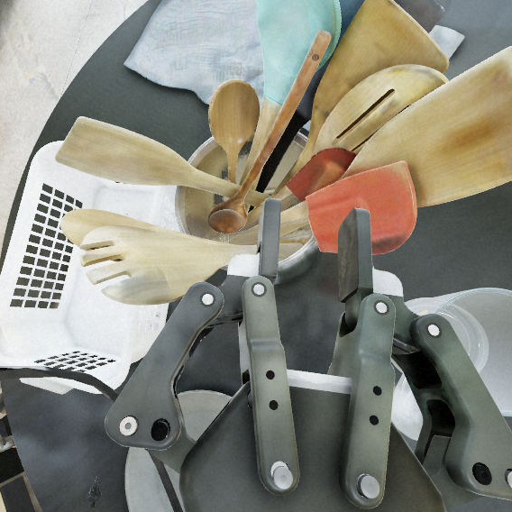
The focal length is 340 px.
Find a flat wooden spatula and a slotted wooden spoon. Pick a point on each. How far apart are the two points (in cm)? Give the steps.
Flat wooden spatula: at (504, 133), depth ≈ 15.6 cm
Slotted wooden spoon: at (416, 80), depth ≈ 18.2 cm
Gap across the image ≈ 4.5 cm
Depth gap = 18.2 - 15.6 = 2.6 cm
Distance = sqrt(gap across the image^2 + depth gap^2) = sqrt(4.5^2 + 2.6^2) = 5.2 cm
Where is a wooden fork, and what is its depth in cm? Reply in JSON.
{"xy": [154, 257], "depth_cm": 21.8}
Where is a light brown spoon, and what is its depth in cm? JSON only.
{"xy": [241, 113], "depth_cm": 30.3}
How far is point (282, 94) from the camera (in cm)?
26.3
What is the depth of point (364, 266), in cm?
13.4
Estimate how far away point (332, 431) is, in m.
0.110
